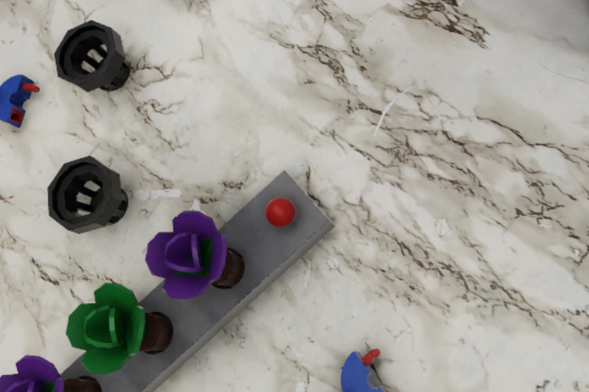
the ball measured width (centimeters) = 1.8
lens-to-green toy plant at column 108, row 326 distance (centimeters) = 34.7
